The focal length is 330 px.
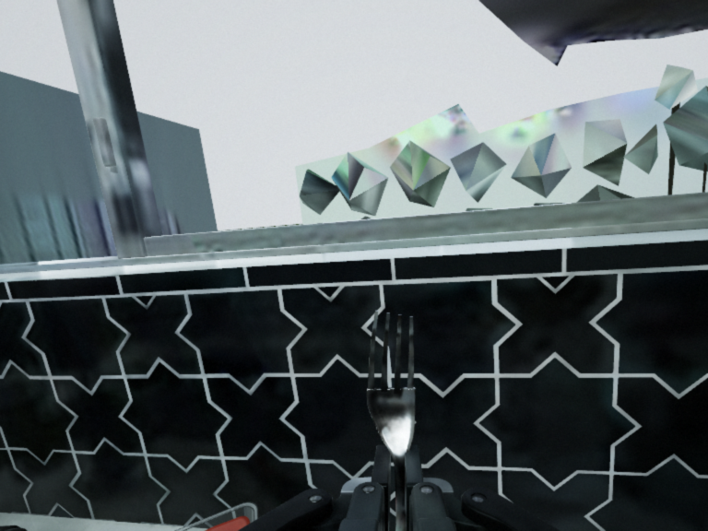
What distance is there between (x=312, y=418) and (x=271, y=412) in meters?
0.049

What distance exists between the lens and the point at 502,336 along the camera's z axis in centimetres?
29.5

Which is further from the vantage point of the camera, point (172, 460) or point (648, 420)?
point (172, 460)

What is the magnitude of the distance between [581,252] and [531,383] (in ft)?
0.441

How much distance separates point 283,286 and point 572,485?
35.8 cm

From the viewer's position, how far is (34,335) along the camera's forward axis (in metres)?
0.453

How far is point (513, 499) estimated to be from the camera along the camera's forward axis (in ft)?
1.061

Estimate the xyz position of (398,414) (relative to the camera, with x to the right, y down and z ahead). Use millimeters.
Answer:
(24, 76, 164)

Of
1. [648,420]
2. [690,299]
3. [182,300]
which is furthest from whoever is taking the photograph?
[182,300]

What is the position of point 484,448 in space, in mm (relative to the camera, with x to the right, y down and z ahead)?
(137, 190, 322)

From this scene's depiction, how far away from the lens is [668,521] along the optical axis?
0.928ft

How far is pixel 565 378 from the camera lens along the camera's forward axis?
0.286 m

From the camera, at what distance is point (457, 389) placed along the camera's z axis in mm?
318

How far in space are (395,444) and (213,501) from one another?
0.393m

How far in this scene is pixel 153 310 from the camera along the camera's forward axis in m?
0.398

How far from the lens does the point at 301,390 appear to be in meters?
0.367

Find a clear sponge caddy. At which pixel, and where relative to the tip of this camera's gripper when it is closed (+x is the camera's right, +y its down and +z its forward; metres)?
[249, 507], offset (-0.137, 0.172, 0.225)

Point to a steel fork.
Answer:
[392, 410]

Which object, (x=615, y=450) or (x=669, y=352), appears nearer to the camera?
(x=669, y=352)
